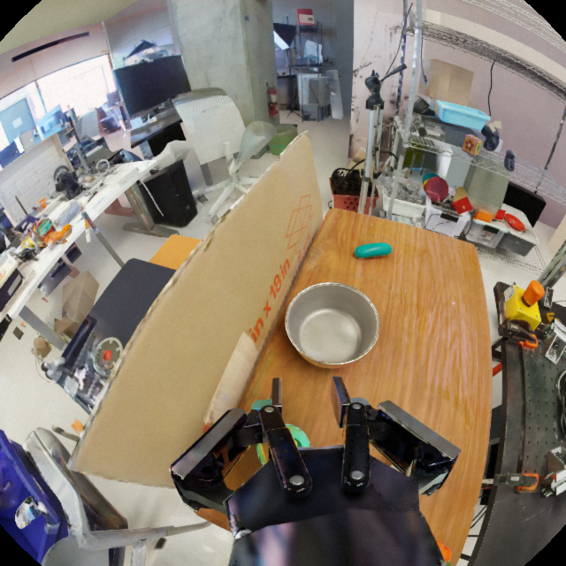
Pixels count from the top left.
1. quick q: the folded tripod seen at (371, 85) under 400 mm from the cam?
no
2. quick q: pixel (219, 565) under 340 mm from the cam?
no
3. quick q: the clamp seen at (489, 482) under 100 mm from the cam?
no
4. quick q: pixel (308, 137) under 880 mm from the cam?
yes
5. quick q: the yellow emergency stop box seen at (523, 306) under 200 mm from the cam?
no
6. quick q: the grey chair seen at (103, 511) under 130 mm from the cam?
no
